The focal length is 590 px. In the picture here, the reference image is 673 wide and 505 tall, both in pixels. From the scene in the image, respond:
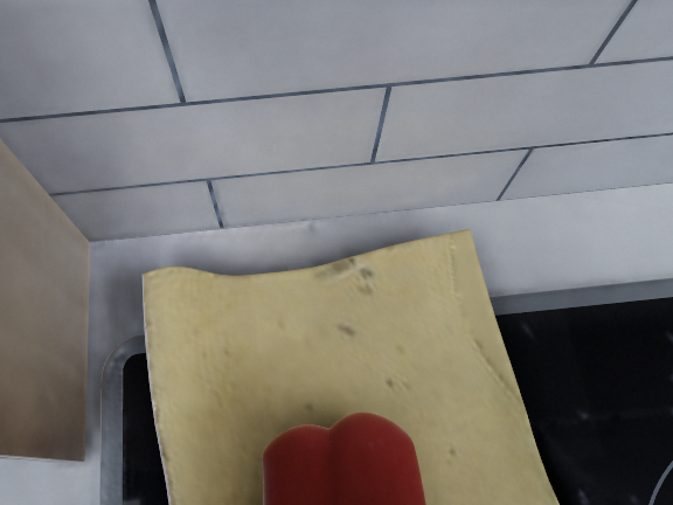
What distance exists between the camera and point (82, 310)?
186 mm

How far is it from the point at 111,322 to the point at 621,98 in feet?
0.55

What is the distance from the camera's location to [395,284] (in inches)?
7.34

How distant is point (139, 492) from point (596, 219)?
17.7 centimetres

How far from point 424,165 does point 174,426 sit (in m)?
0.11

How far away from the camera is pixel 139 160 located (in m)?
0.16

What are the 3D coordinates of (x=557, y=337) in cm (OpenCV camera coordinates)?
(7.1, 2.7, 19.4)

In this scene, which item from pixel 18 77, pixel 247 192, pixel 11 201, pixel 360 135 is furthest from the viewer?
pixel 247 192

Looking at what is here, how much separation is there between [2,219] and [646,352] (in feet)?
0.63

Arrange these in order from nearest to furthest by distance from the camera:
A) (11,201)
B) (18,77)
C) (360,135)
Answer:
(18,77) → (11,201) → (360,135)

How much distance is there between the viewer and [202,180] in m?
0.17

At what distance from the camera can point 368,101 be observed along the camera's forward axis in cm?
14.7

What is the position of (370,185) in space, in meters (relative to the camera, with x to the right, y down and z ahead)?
(0.011, -0.022, 0.191)

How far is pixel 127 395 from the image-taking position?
0.586ft

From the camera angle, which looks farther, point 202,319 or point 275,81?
point 202,319

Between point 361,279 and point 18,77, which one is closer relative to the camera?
point 18,77

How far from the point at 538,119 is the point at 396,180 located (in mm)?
45

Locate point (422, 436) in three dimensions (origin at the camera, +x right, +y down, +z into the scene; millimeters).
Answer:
(25, 53, 171)

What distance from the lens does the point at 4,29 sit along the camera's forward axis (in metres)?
0.11

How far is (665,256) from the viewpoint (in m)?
0.21

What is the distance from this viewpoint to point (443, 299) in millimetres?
186

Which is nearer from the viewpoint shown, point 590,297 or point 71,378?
point 71,378

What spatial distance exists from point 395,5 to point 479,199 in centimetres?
10.7
